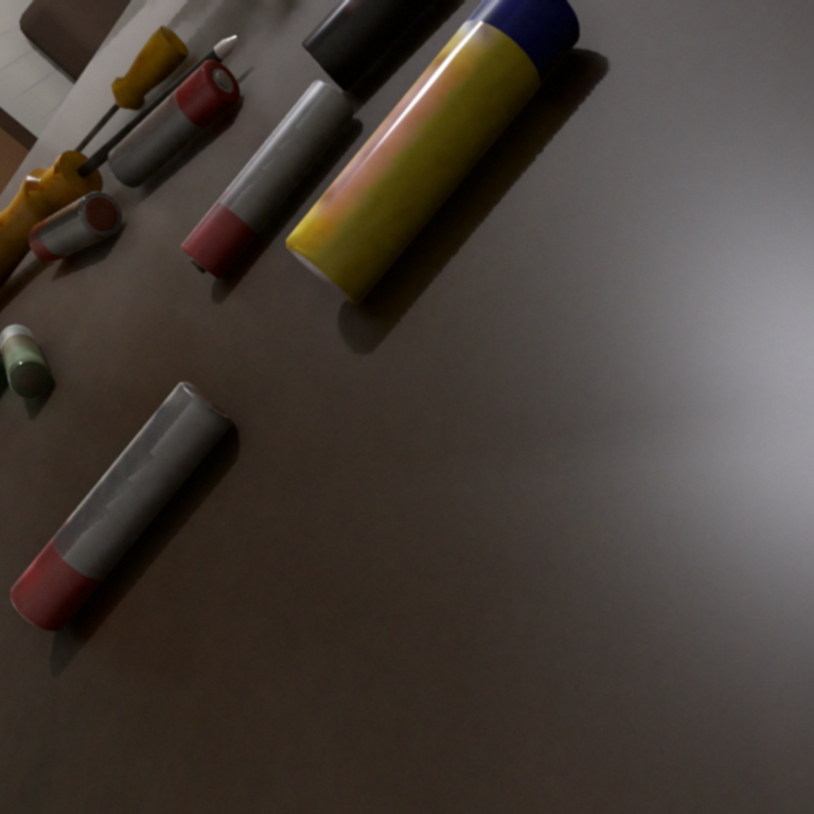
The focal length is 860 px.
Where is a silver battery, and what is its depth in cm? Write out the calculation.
Position in the image: (78, 217)
Opposite edges: (65, 207), (85, 247)
Size in pixels = sqrt((85 - 65)^2 + (247 - 207)^2) = 45 px
True size ≈ 1.4 cm
Depth = focal length * true size / size in pixels = 860 * 1.4 / 45 = 26.8 cm
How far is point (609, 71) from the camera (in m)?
0.115
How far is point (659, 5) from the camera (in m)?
0.115
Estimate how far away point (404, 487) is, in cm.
9.7
